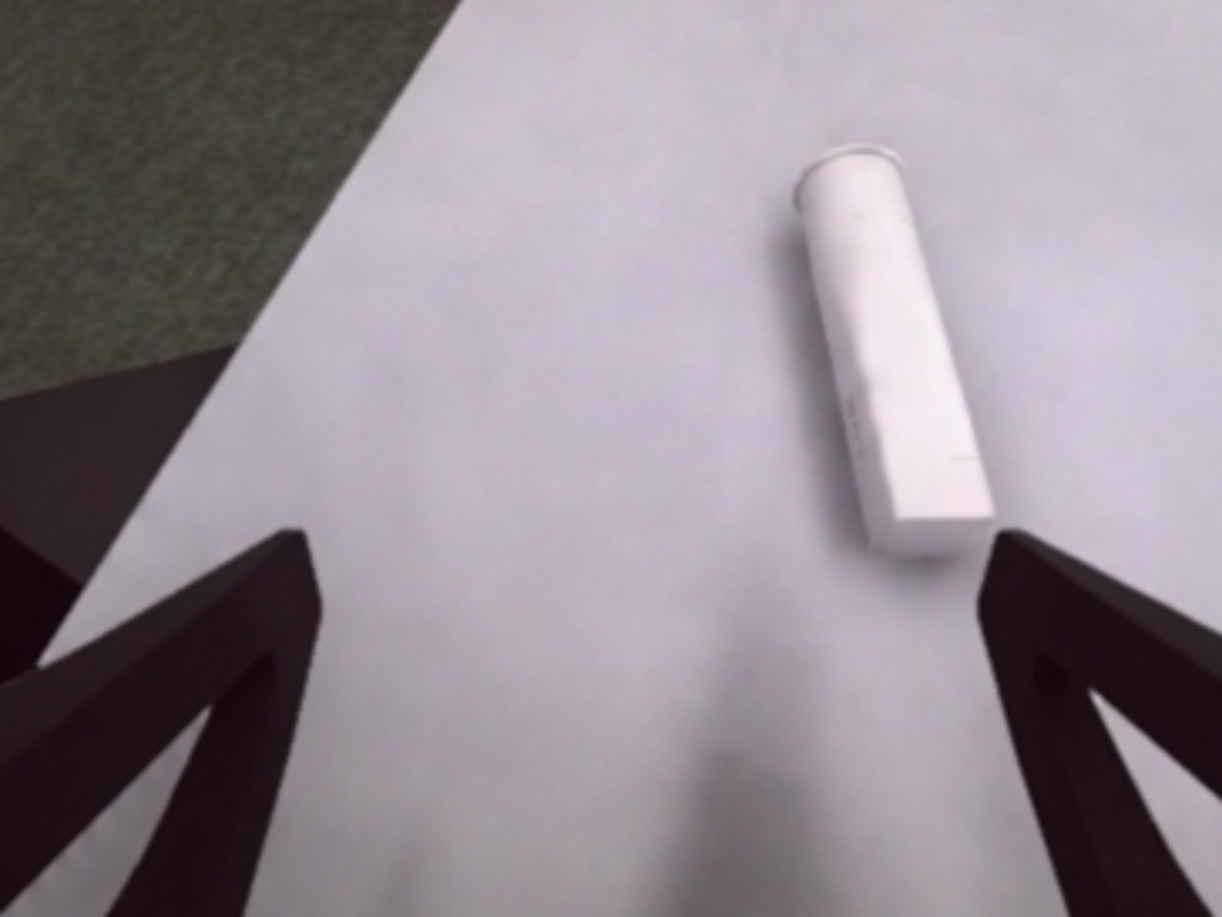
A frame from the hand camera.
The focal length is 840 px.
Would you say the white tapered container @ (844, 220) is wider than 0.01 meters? Yes.
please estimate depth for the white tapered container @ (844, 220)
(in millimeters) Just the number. 179
